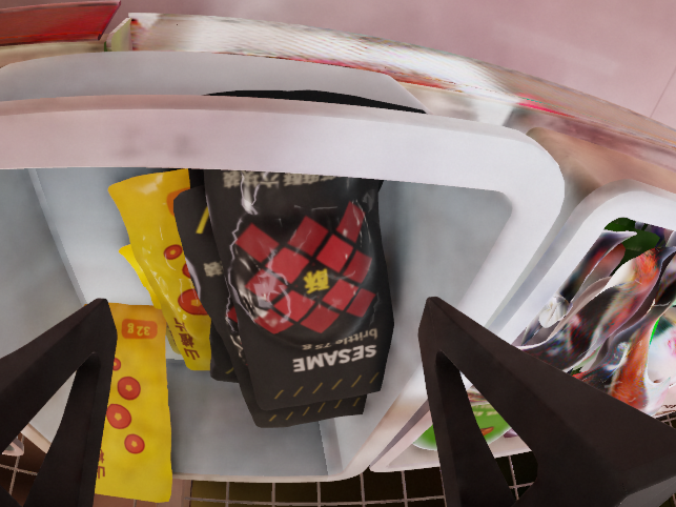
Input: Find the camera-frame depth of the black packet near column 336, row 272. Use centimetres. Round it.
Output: 20 centimetres
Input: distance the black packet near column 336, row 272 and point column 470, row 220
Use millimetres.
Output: 68 millimetres
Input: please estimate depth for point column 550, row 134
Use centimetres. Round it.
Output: 22 centimetres
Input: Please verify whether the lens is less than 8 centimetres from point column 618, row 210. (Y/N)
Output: N
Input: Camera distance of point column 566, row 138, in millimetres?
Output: 220 millimetres
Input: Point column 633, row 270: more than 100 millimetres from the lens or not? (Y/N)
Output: Y
